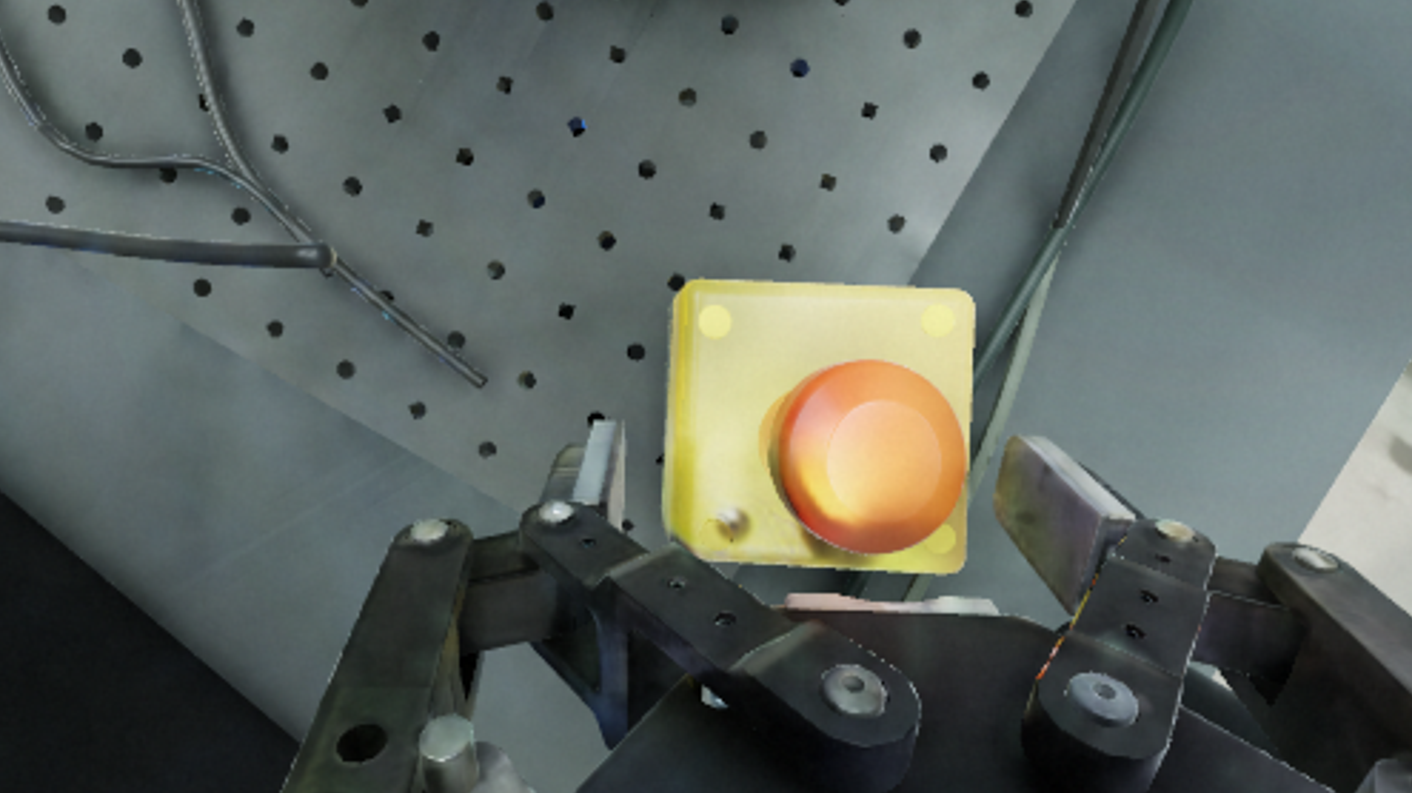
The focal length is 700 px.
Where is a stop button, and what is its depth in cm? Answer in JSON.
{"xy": [808, 426], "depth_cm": 13.6}
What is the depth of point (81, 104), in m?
0.21
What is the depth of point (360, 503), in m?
0.23
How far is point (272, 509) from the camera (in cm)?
23.3
